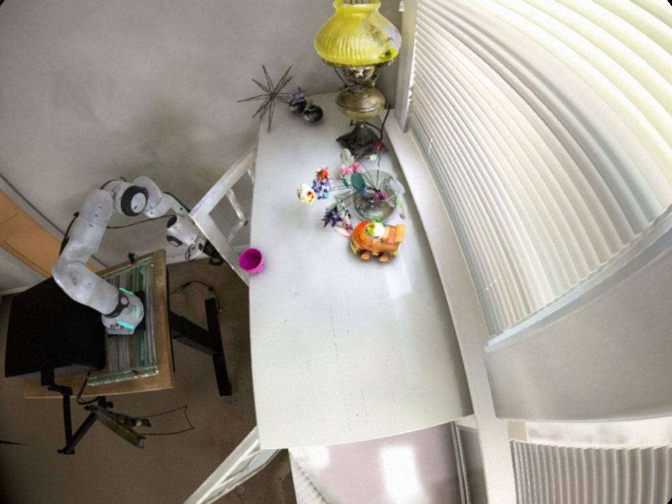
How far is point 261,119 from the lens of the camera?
94.3 cm

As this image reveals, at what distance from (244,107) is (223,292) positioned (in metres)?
1.226

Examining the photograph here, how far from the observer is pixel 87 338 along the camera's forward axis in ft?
2.726

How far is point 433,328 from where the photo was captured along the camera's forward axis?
1.871ft

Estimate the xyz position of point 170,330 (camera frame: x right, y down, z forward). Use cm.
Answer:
(-69.1, 32.7, 103.0)

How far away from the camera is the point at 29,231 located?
1.225m

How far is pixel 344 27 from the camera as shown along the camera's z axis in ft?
1.546

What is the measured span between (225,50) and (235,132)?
1.270 ft

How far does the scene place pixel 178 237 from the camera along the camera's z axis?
43.04 inches

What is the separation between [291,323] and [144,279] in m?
0.852

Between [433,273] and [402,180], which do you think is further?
[402,180]

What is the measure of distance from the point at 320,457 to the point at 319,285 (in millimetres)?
467

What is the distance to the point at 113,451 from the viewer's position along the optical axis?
1237 millimetres

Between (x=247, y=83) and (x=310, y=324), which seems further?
(x=247, y=83)

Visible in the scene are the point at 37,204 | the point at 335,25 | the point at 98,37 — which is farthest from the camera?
the point at 37,204

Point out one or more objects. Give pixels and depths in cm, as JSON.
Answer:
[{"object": "small round black container", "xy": [309, 113], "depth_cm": 87.5}, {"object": "cupboard door", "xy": [251, 455], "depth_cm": 63.1}, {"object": "pink container", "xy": [249, 257], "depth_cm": 66.9}, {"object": "yellow shade lamp", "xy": [352, 35], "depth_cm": 47.1}, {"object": "starburst ornament", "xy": [273, 96], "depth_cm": 85.9}, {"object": "orange toy car", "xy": [369, 233], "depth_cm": 62.0}]

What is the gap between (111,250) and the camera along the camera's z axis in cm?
166.0

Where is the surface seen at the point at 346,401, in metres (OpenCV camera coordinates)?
(0.021, 0.293, 0.512)
